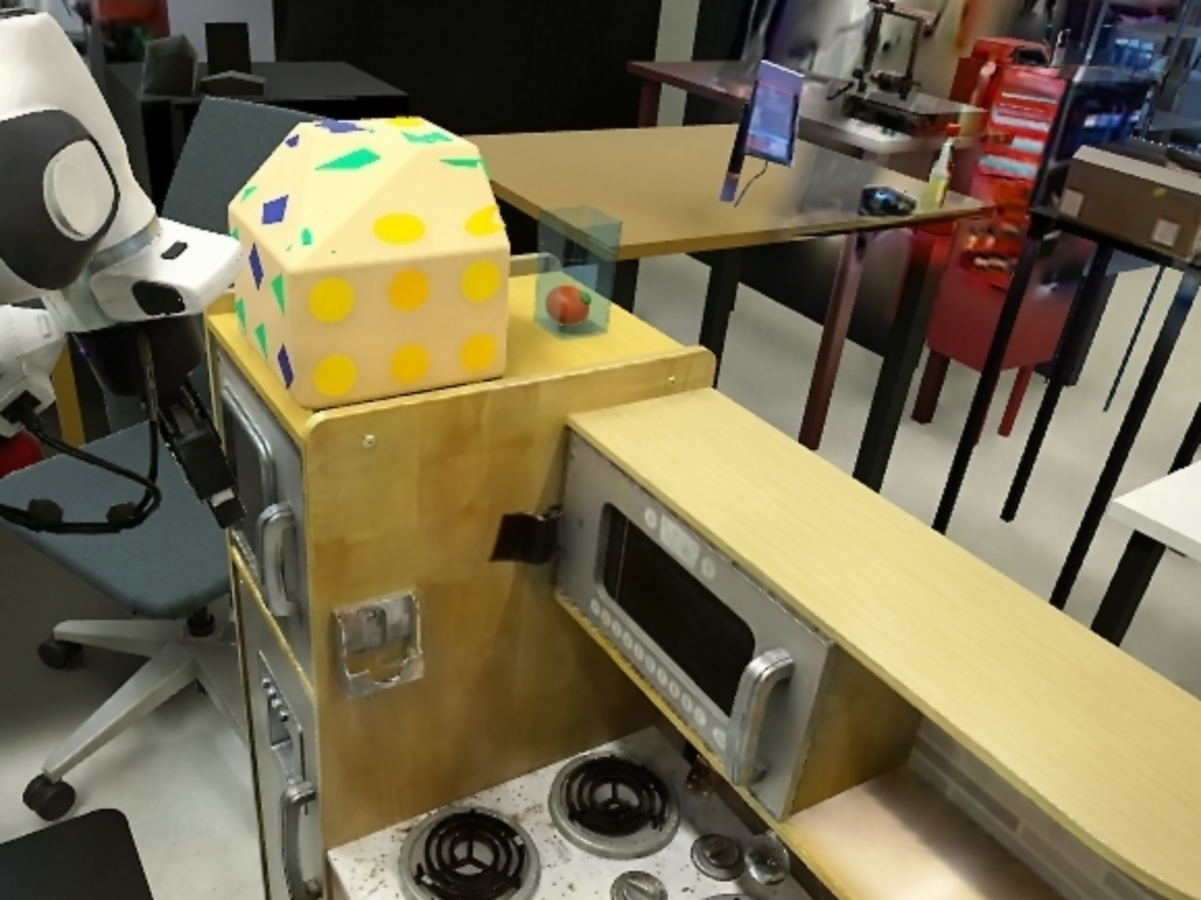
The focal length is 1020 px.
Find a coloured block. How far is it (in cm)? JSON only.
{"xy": [318, 295], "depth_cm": 74.2}
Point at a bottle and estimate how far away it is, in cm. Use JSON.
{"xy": [934, 187], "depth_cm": 175.3}
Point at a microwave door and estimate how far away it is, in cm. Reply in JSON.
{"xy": [648, 550], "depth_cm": 81.6}
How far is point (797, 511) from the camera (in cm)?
75.3
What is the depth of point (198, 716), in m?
1.890
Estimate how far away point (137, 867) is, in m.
0.778
